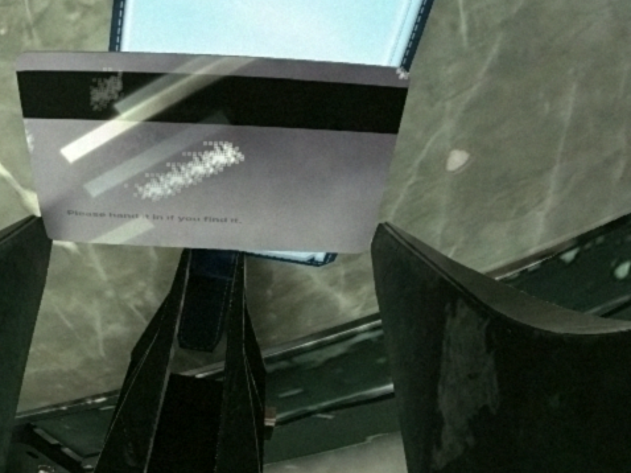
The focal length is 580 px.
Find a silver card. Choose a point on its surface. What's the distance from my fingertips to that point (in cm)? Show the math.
Where the fingertips would meet: at (205, 212), depth ≈ 14.2 cm
Silver card: at (246, 173), depth ≈ 13.5 cm
Forward = object depth − fingertip depth = 13.5 − 14.2 = -0.7 cm
Right of the fingertips ≈ 1.0 cm
Down from the fingertips ≈ -0.9 cm
Straight-line distance = √(forward² + right² + down²) = √((-0.7)² + 1.0² + (-0.9)²) = 1.5 cm
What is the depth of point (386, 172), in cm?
13.6
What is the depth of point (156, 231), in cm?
14.6
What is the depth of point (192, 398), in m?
0.274
